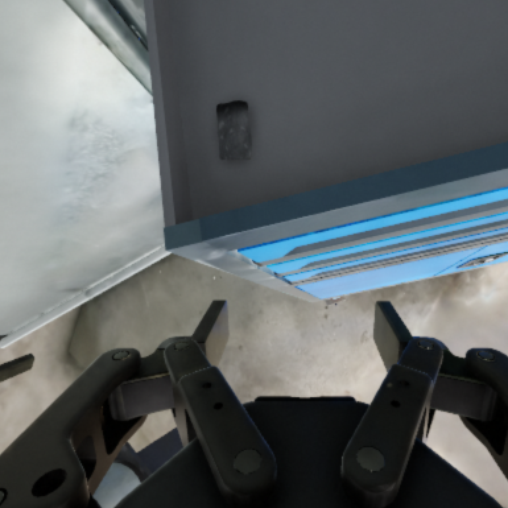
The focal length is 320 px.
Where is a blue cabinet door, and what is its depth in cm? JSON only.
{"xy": [494, 254], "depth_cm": 72.8}
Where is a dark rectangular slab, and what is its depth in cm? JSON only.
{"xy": [240, 136], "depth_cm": 31.0}
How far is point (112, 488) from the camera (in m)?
0.599
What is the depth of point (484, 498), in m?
0.067
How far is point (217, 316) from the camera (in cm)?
14.1
